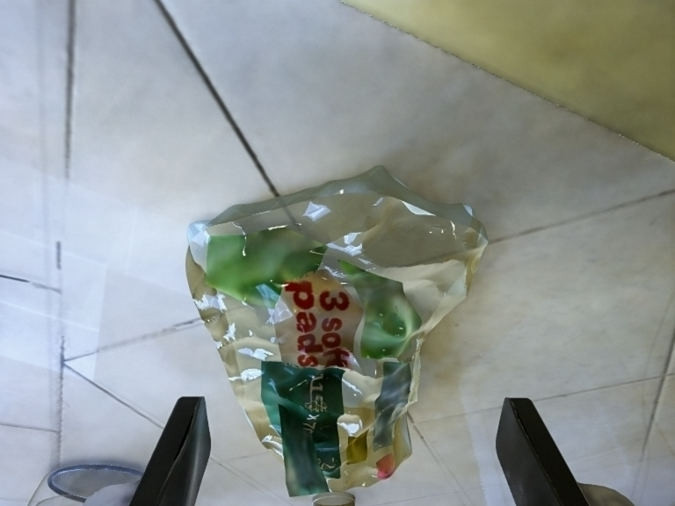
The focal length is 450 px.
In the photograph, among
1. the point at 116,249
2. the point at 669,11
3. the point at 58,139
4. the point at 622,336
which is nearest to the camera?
the point at 669,11

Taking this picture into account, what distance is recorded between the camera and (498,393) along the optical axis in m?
0.20

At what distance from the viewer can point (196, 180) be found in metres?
0.11

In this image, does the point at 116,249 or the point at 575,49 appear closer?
the point at 575,49

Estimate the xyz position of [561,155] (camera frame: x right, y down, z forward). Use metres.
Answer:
(0.055, -0.024, 0.110)

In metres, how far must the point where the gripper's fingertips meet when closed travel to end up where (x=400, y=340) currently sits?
0.03

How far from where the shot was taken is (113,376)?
0.572 ft

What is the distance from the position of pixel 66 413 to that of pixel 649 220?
0.756 feet

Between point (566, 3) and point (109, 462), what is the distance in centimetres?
26.9

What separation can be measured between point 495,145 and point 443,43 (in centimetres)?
3.0

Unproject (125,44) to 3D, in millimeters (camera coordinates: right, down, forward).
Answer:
(-42, -41, 89)

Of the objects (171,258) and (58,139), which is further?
(171,258)

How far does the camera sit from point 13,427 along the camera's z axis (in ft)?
0.66

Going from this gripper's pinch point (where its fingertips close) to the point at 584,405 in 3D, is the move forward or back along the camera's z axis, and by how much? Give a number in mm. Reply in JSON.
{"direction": "forward", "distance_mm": 63}

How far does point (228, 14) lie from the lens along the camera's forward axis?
86 mm

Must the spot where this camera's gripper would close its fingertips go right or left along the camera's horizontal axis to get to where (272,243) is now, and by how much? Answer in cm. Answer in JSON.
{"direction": "left", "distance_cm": 2.1}

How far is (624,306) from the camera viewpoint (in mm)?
154

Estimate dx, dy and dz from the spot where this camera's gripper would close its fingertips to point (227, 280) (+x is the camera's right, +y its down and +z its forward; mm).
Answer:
(-33, -37, -27)

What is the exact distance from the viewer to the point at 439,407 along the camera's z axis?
7.95 inches

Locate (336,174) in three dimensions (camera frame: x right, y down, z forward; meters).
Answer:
(0.000, -0.020, 0.112)

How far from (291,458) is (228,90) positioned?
11.7 centimetres

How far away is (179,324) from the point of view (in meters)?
0.15

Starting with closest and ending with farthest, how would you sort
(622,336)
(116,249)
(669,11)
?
1. (669,11)
2. (116,249)
3. (622,336)

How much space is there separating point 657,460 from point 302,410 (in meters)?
0.23

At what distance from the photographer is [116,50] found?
8.9cm

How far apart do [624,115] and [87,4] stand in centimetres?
11.3

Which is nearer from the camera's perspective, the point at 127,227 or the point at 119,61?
the point at 119,61
